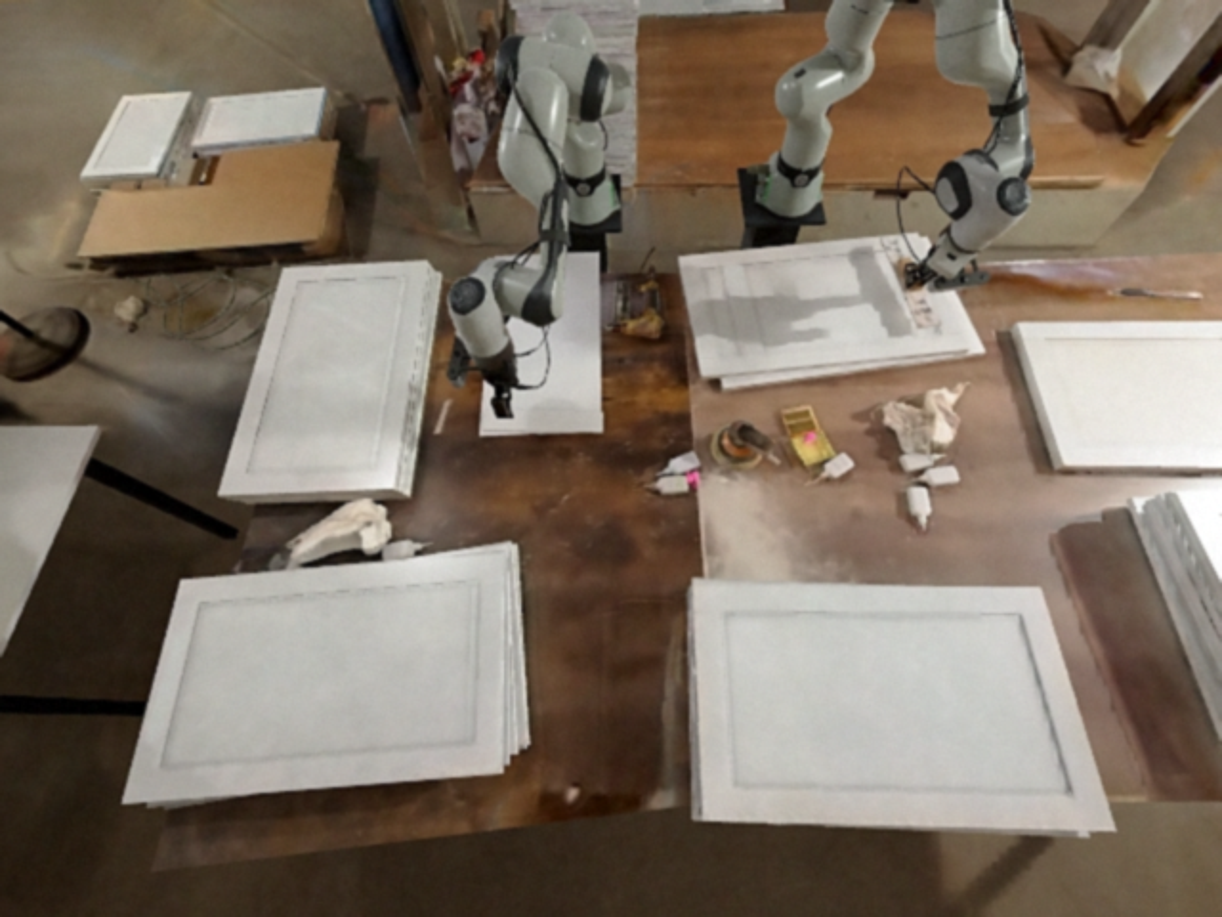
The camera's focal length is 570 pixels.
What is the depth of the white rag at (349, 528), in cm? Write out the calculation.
Actual size: about 19.1 cm
Edge pixels: (298, 535), (389, 523)
Apparent size = sqrt((389 - 298)^2 + (535 - 523)^2) = 92 px
Distance from the camera = focal length * actual size / apparent size = 570 * 19.1 / 92 = 118.3 cm
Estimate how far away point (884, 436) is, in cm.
132.3
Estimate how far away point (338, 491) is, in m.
1.24
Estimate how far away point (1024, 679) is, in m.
1.01
